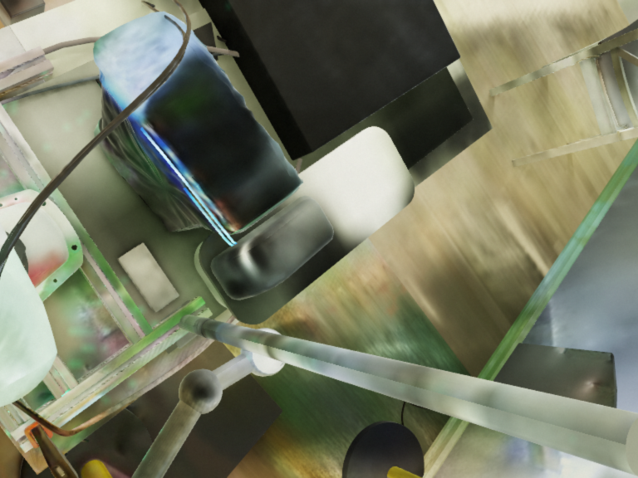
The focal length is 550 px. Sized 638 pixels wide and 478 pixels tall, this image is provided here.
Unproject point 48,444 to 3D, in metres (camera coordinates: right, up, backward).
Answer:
(-0.387, -0.294, -0.768)

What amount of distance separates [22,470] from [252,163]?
45.94 inches

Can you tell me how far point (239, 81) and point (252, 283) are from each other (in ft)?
1.424

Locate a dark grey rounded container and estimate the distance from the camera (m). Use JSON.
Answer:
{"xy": [247, 265], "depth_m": 0.782}

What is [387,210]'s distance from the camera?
1.019 meters

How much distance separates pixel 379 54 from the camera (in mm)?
1095

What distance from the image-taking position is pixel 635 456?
0.820ft

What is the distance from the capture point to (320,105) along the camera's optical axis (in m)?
1.017

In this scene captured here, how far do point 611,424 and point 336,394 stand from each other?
1.753m

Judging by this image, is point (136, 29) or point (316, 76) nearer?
point (136, 29)

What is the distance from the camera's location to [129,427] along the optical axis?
1534mm

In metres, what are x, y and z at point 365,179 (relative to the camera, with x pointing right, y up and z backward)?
(0.083, 0.108, -0.998)

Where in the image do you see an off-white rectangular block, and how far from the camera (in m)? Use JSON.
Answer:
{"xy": [159, 289], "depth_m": 0.913}

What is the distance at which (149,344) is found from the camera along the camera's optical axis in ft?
2.926

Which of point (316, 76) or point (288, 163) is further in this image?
point (316, 76)

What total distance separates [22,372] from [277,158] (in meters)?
0.462

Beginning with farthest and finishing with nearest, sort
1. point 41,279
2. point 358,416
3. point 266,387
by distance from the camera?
point 358,416
point 266,387
point 41,279

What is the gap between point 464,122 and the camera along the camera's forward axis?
131.0 cm

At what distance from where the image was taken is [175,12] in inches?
38.71
